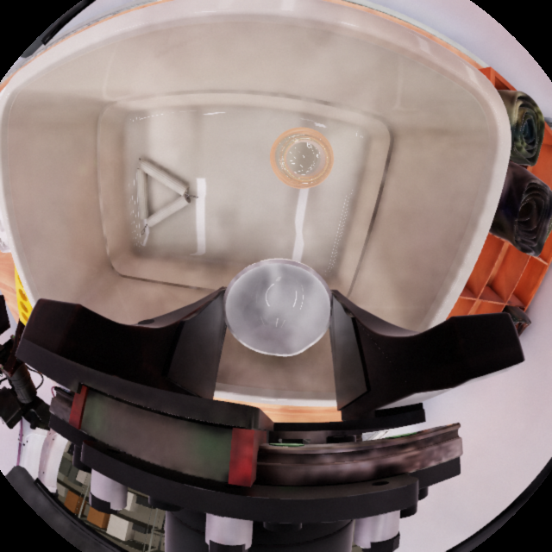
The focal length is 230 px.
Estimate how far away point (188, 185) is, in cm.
20.8
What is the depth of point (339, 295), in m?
0.129
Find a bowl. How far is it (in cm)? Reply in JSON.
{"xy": [255, 307], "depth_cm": 15.3}
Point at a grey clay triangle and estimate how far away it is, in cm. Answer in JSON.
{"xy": [172, 207], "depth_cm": 20.8}
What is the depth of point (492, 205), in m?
0.070
